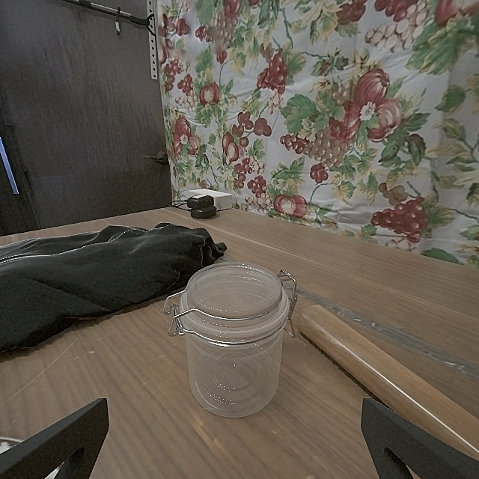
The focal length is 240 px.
Seen from the wrist camera, the spot at pixel x=269, y=443 sits off the gripper axis vertically, at 75 mm down.
Getting the TCP in line with the clear container at x=234, y=334 takes 1 mm left and 5 mm up.
The left/right gap between the gripper fingers and the spot at pixel x=20, y=345 measures 195 mm left.
